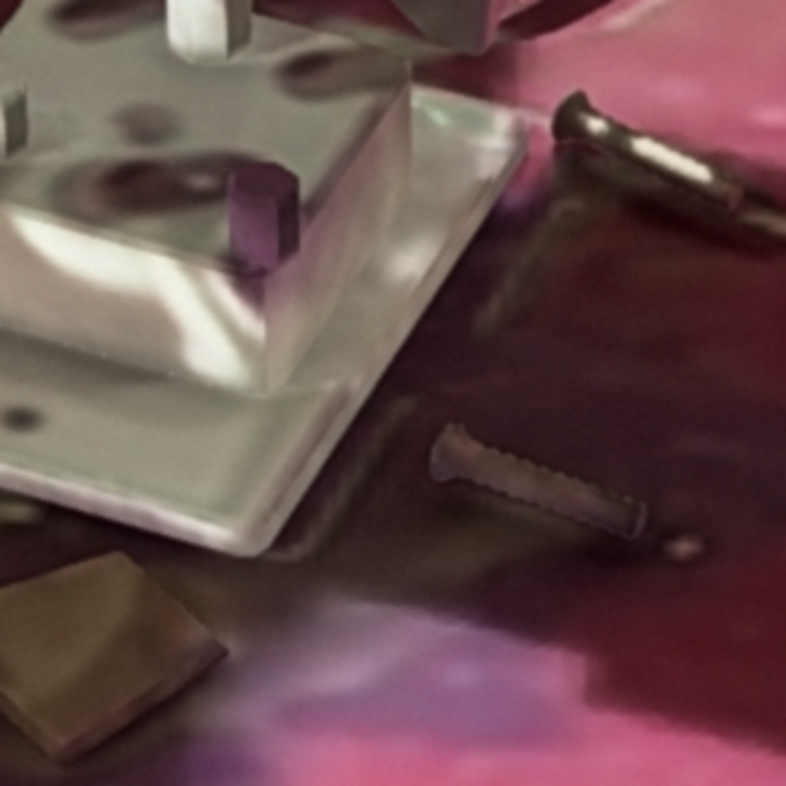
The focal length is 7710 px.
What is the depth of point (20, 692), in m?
0.57
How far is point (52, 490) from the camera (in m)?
0.59
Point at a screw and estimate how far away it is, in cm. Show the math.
Location: (465, 452)
Edges: (435, 448), (645, 511)
Apparent size = √((645 − 435)² + (511 − 448)²) = 219 px
True size ≈ 1.7 cm
Distance from the camera = focal length × true size / apparent size = 7710 × 1.7 / 219 = 59.8 cm
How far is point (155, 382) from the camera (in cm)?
59.4
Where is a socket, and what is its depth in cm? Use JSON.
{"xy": [109, 203], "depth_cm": 59.2}
